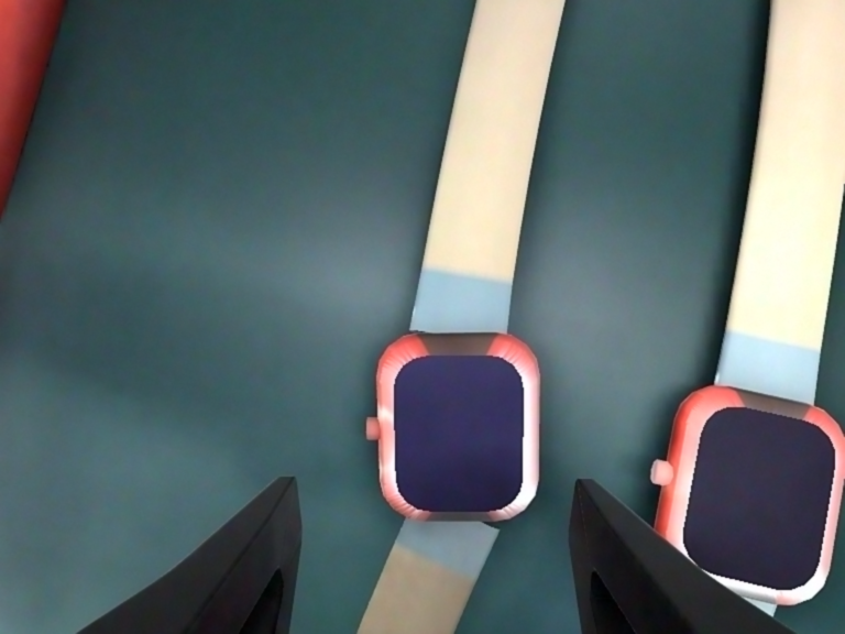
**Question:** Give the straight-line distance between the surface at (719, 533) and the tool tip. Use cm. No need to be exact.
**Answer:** I estimate 6 cm.

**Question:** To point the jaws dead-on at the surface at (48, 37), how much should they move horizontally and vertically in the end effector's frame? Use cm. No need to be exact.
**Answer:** The gripper should go 9 cm to the left and 7 cm up.

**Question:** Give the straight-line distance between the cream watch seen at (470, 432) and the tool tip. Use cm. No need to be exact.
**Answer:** I estimate 3 cm.

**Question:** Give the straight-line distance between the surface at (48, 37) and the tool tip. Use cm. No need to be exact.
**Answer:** I estimate 14 cm.

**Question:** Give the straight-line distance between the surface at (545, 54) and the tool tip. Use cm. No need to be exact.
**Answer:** I estimate 11 cm.

